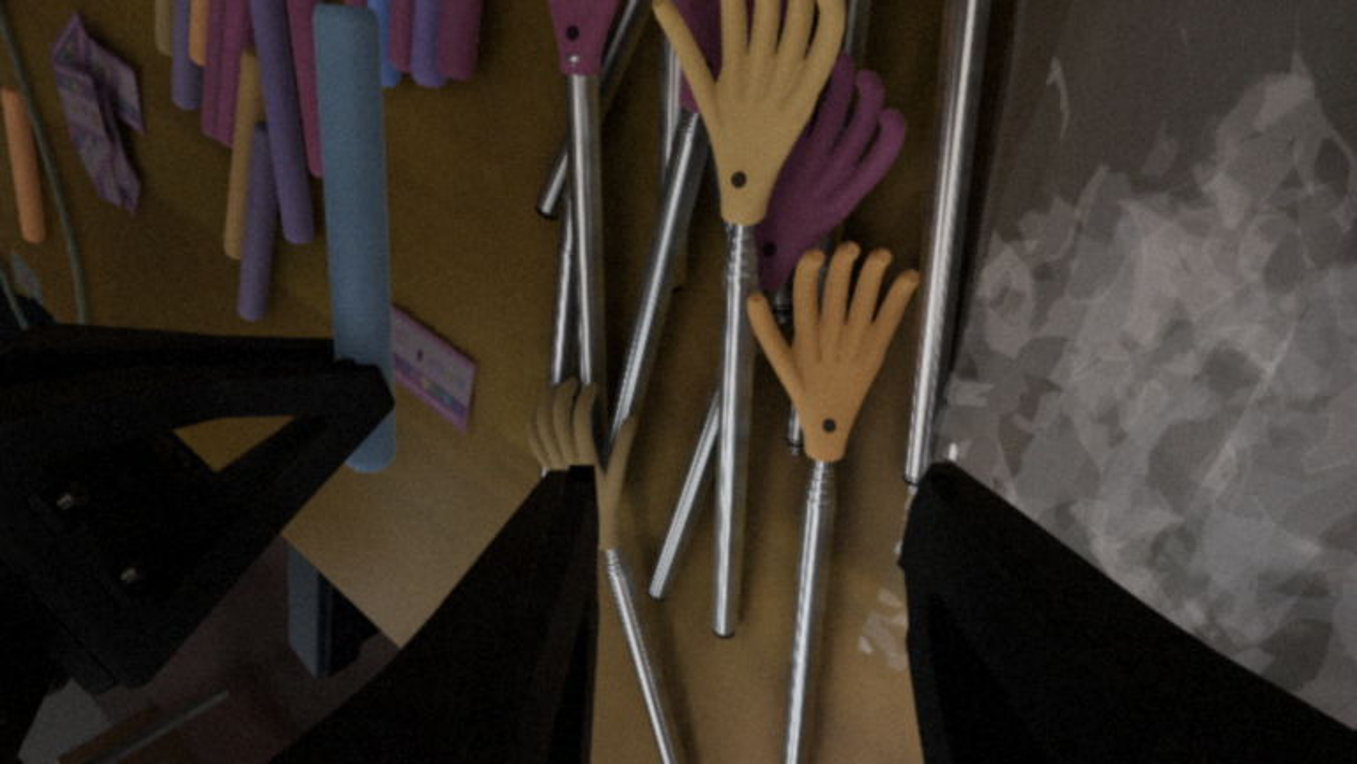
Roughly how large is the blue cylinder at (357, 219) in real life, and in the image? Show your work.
Actual size ≈ 7.6 cm
Edge pixels: (344, 5), (367, 364)
Size in pixels = √((367 − 344)² + (364 − 5)²) = 360 px
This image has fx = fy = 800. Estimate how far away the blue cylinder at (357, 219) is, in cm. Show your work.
Depth = focal length × actual size / size in pixels = 800 × 7.6 / 360 = 16.9 cm
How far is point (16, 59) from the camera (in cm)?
49.8
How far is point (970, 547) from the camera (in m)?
0.07
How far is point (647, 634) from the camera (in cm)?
29.9
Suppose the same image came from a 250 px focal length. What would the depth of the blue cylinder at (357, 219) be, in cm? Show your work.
Depth = focal length × actual size / size in pixels = 250 × 7.6 / 360 = 5.3 cm
